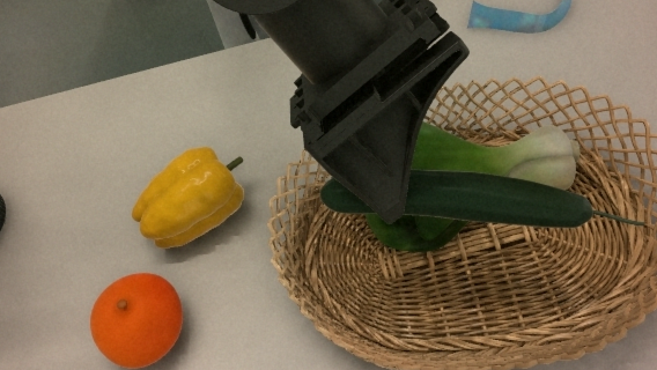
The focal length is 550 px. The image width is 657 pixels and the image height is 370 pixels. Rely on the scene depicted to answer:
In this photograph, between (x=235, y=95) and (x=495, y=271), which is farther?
(x=235, y=95)

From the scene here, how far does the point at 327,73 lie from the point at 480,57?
12.75 inches

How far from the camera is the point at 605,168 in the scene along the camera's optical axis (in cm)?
46.7

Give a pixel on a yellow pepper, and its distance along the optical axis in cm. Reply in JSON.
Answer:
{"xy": [187, 208], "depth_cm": 45.6}

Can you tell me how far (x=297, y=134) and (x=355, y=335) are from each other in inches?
8.63

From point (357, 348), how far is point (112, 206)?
0.970 feet

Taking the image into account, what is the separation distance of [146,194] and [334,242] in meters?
0.17

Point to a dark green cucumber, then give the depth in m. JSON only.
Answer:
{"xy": [552, 212], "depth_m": 0.344}

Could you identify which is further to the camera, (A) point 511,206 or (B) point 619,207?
(B) point 619,207

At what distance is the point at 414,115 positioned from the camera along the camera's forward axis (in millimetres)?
315

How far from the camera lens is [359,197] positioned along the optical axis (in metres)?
0.34

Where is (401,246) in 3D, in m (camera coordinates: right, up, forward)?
(0.059, -0.050, 0.447)

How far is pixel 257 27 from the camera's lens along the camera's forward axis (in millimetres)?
846

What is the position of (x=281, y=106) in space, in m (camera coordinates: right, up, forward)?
(-0.050, 0.082, 0.576)

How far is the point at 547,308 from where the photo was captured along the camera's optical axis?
0.43 metres

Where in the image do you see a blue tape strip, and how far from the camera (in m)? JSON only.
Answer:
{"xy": [519, 19], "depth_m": 0.583}

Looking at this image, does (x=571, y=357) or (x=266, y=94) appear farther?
(x=266, y=94)

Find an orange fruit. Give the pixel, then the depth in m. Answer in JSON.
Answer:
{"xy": [134, 331], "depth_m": 0.408}

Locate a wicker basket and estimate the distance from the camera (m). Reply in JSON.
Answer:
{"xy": [591, 289], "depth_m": 0.427}

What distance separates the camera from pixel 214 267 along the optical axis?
1.590ft

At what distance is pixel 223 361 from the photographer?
1.439ft

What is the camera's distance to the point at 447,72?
0.29 m
